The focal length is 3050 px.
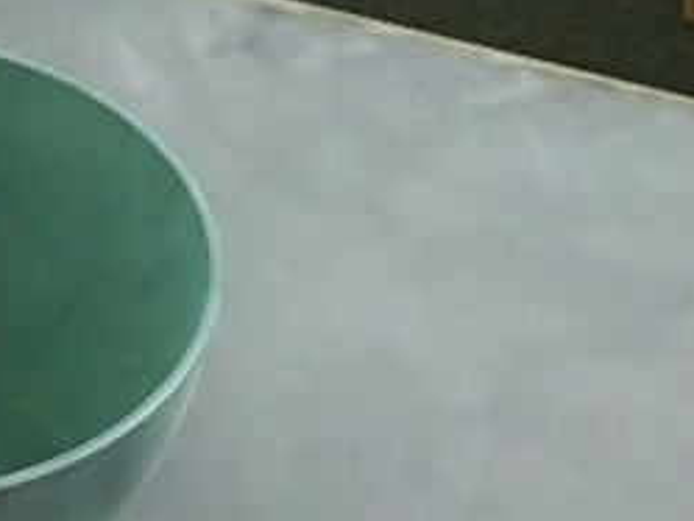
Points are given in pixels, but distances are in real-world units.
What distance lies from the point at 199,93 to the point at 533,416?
142mm

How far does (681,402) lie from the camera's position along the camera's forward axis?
0.736 metres

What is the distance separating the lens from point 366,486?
0.702 meters

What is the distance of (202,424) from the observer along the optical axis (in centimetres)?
71.1

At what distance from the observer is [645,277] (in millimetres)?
770

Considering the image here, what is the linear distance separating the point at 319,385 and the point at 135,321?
64mm

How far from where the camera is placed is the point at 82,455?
1.939ft

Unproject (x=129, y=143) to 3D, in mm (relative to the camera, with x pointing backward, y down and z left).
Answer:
(-673, -26, 48)

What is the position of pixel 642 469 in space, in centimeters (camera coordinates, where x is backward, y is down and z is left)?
(-71.7, 4.9, -6.9)

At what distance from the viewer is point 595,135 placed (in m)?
0.812

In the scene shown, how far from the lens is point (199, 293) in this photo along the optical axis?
0.647 meters

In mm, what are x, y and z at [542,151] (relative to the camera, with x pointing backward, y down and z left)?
(-804, -28, -51)

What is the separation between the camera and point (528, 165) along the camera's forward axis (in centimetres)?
79.9

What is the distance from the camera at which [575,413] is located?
2.391 feet
